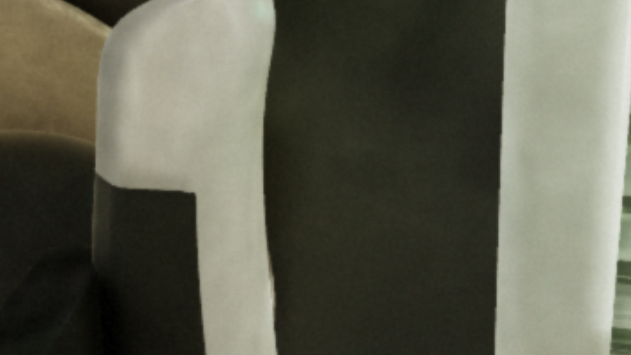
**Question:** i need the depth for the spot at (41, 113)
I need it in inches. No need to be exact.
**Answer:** 11 in.

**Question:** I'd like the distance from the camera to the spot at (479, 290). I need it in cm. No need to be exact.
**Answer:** 29 cm.

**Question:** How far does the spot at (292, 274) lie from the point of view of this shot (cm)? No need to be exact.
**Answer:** 29 cm.

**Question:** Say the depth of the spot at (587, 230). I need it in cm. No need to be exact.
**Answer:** 8 cm.

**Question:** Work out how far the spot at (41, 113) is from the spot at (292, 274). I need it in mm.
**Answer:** 78 mm.

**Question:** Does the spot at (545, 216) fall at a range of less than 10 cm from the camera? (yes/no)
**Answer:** Yes.

